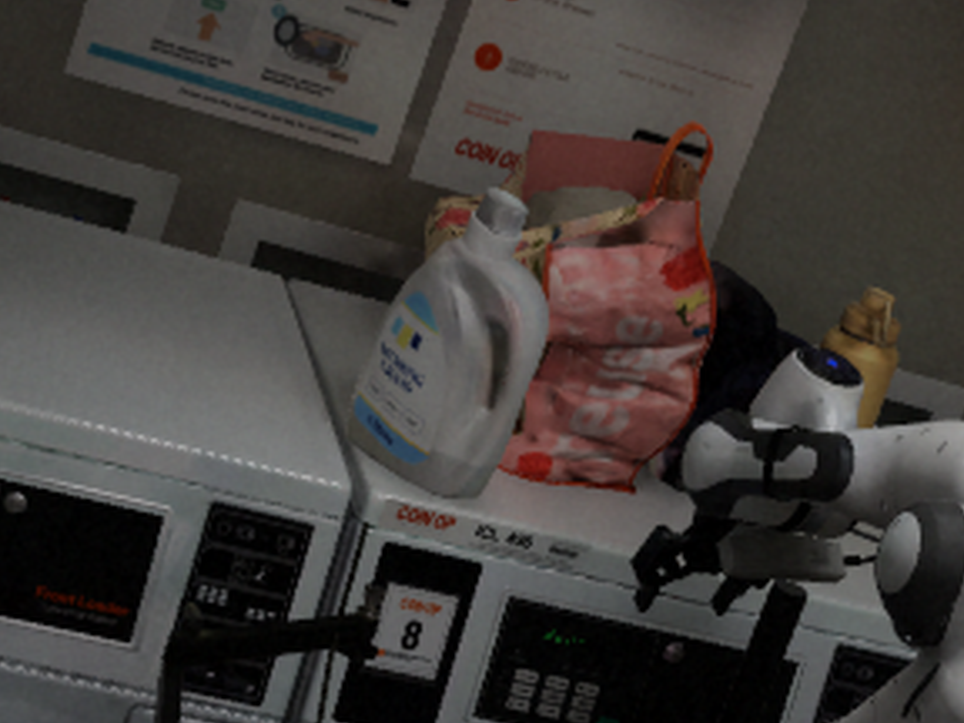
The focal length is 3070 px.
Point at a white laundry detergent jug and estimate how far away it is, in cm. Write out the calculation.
Pixel: (463, 309)
Endpoints: (405, 480), (503, 234)
Apparent span = sqrt((503 - 405)^2 + (480 - 234)^2) = 265 px
Real span ≈ 27.2 cm
Distance from the camera = focal length * real span / apparent span = 3070 * 27.2 / 265 = 315.1 cm
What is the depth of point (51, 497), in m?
2.984
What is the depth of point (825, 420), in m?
2.869
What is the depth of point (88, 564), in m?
3.009
